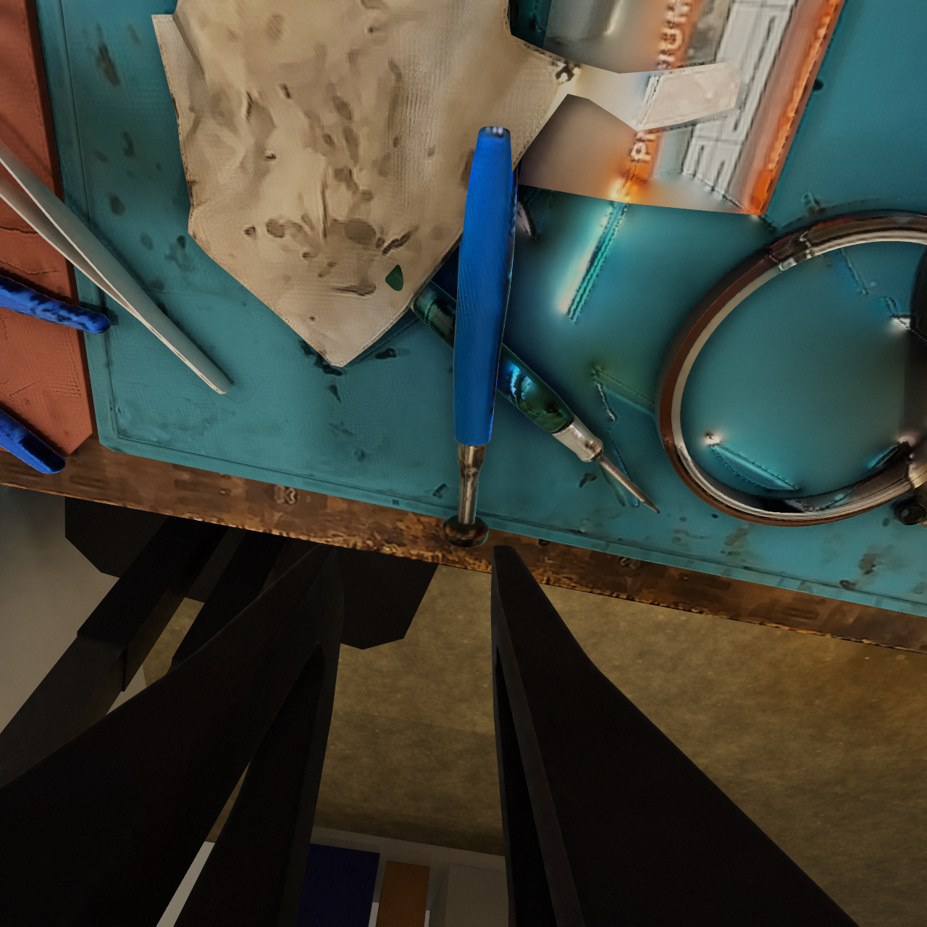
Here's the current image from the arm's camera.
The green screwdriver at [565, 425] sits 8.2 cm from the gripper's fingertips.
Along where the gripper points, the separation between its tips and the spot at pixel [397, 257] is 7.8 cm.
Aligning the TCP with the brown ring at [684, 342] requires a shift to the right.
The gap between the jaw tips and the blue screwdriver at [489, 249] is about 7.7 cm.
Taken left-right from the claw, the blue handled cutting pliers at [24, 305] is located 10.9 cm to the left.
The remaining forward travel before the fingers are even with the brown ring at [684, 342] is 7.3 cm.
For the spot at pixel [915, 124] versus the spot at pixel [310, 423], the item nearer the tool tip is the spot at pixel [310, 423].
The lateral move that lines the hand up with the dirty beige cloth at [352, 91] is 1.7 cm to the left.
